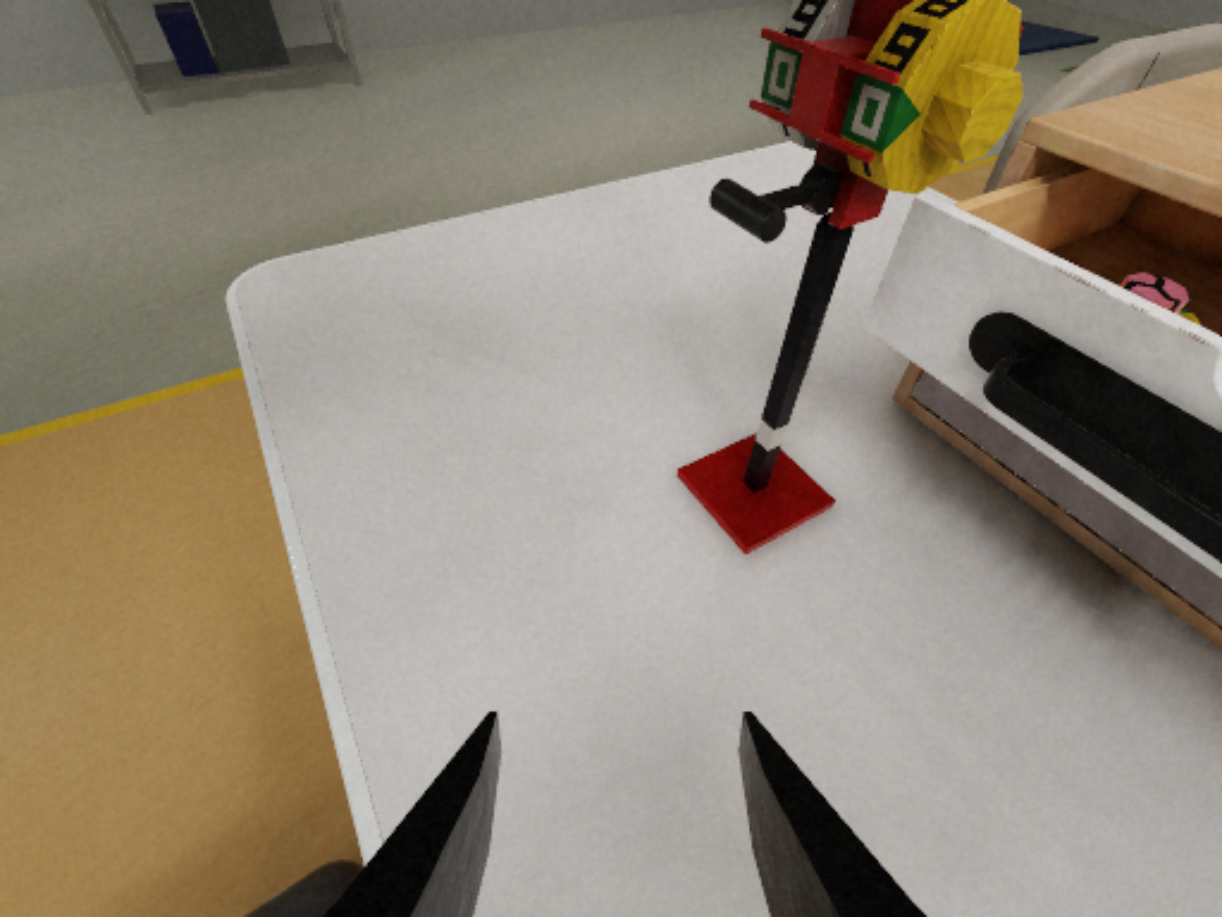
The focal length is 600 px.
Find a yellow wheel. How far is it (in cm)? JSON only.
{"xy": [905, 134], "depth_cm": 20.8}
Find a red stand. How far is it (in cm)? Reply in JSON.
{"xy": [772, 502], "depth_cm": 39.6}
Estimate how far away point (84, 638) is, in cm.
111.1
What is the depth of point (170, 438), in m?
1.456
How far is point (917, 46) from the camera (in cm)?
19.1
